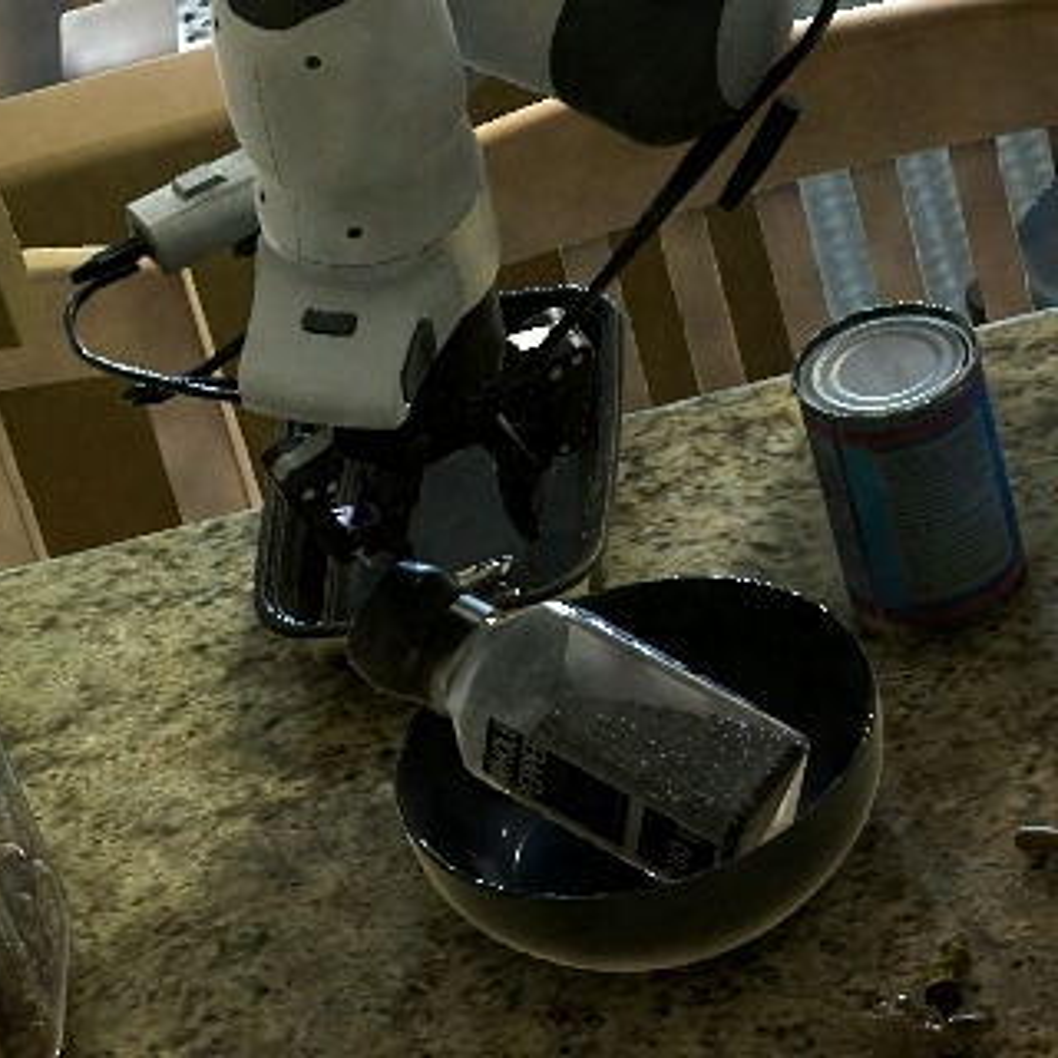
Query: I'd like to know the width of the blue can.
Result: 0.07 m
Query: How long does the blue can measure from end to end?
Result: 0.13 m
Query: the depth at the blue can?
Result: 1.78 m
